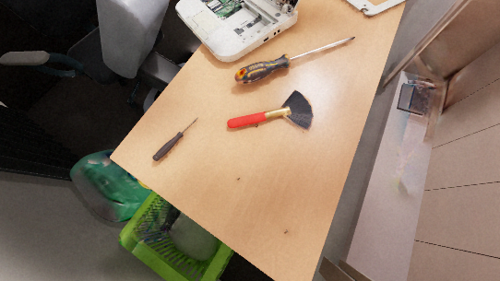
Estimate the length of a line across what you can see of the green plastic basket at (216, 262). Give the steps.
True span: about 38.5 cm
Edge pixels: (133, 215), (218, 279)
Apparent span = sqrt((218 - 133)^2 + (279 - 215)^2) = 106 px
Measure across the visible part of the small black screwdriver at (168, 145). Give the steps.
True span: about 8.7 cm
Edge pixels: (154, 160), (190, 123)
Apparent span = sqrt((190 - 154)^2 + (160 - 123)^2) = 52 px
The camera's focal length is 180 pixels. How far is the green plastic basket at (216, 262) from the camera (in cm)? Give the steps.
Distance = focal length * true span / apparent span = 180 * 38.5 / 106 = 65.4 cm
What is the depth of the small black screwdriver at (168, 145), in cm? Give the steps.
Distance = focal length * true span / apparent span = 180 * 8.7 / 52 = 30.1 cm
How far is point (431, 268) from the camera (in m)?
0.261
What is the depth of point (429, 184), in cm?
33.1
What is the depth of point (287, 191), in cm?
27.0
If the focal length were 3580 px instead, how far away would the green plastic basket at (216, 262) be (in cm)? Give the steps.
Distance = focal length * true span / apparent span = 3580 * 38.5 / 106 = 1300.3 cm
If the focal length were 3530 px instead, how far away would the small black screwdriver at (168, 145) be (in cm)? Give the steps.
Distance = focal length * true span / apparent span = 3530 * 8.7 / 52 = 590.6 cm
